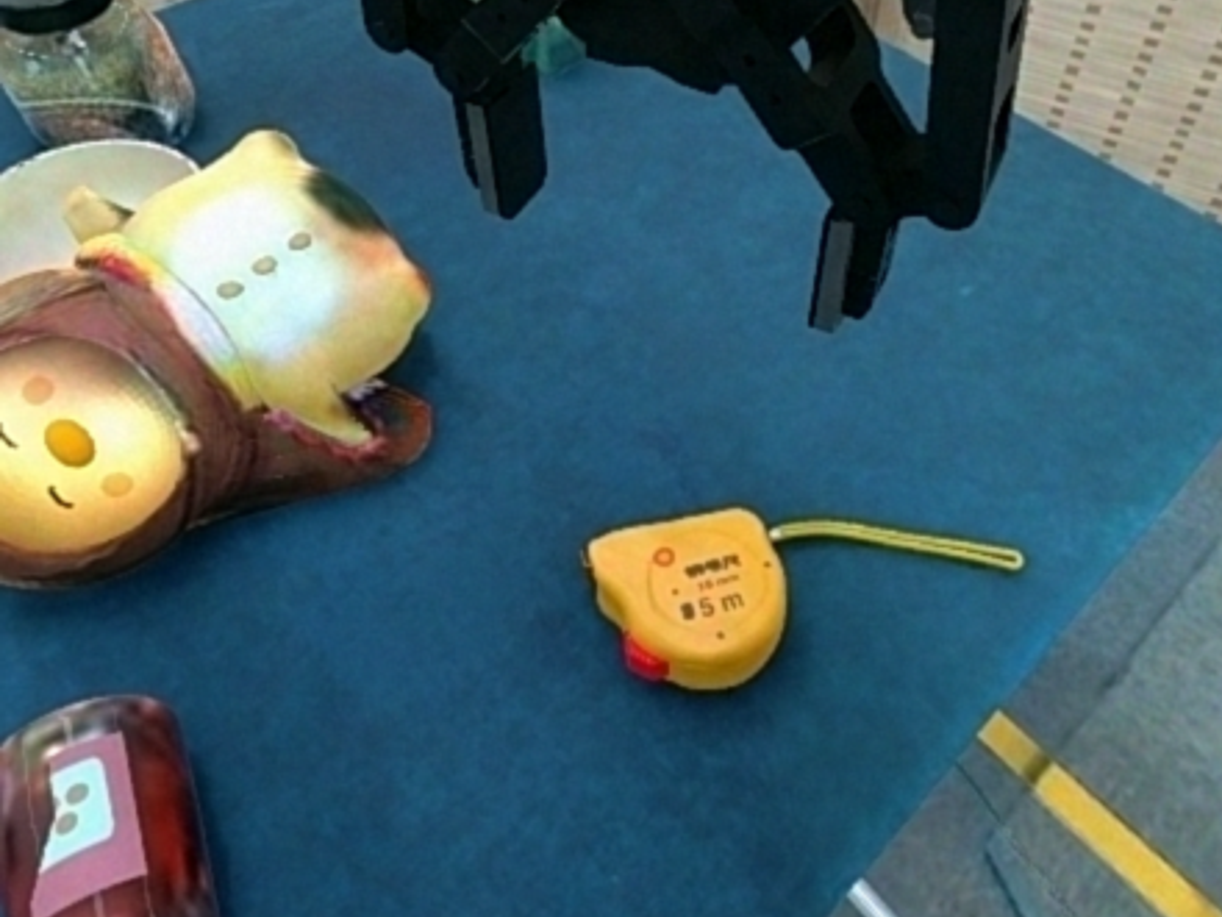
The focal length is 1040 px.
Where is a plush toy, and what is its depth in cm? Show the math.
Position in the image: (181, 329)
Opposite edges: (143, 205), (240, 516)
Span in the image = √((240 - 143)² + (516 - 205)²) = 326 px
Real span ≈ 14.0 cm
Depth = focal length · real span / span in the image = 1040 · 14.0 / 326 = 44.7 cm
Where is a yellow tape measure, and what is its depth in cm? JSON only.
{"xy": [692, 568], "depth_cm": 42.5}
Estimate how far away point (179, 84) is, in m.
0.627
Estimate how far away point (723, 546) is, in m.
0.432
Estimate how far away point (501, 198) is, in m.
0.267
